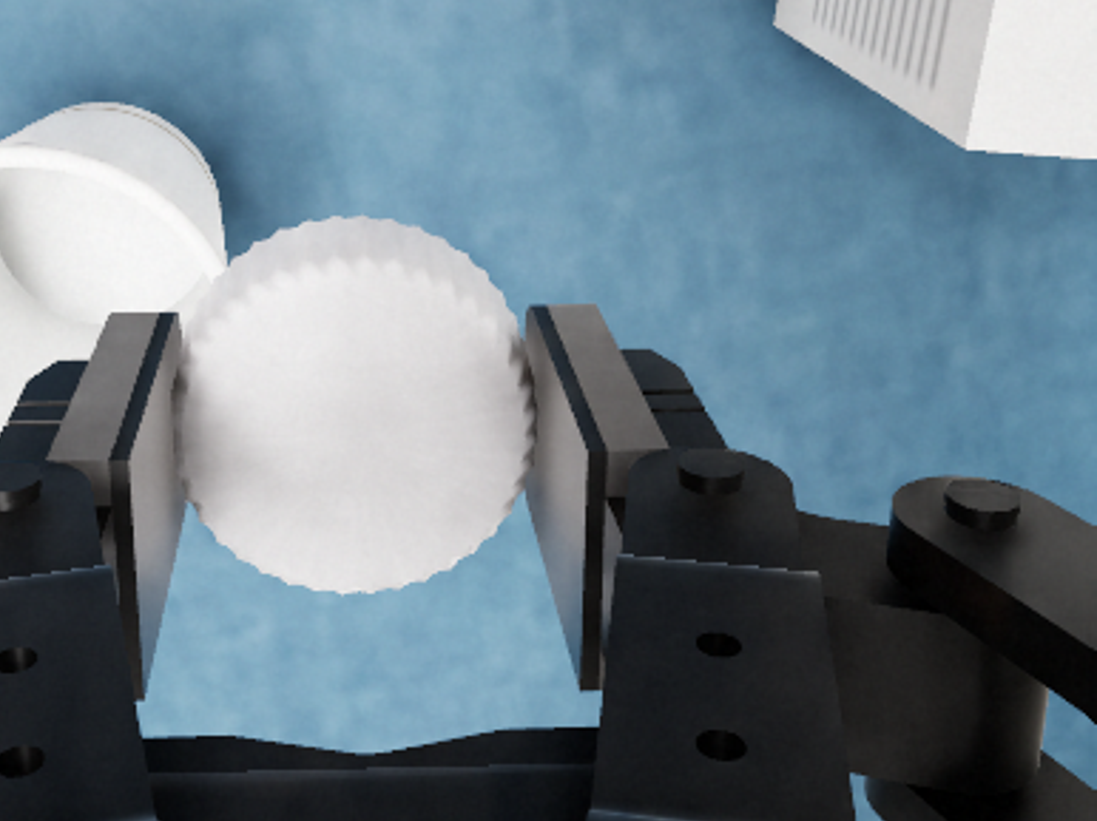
<question>check: width of the white cap < 70 millimeters? True or false?</question>
<answer>True</answer>
<question>What's the depth of the white cap in this frame?</question>
<answer>Estimated at 148 millimeters.</answer>
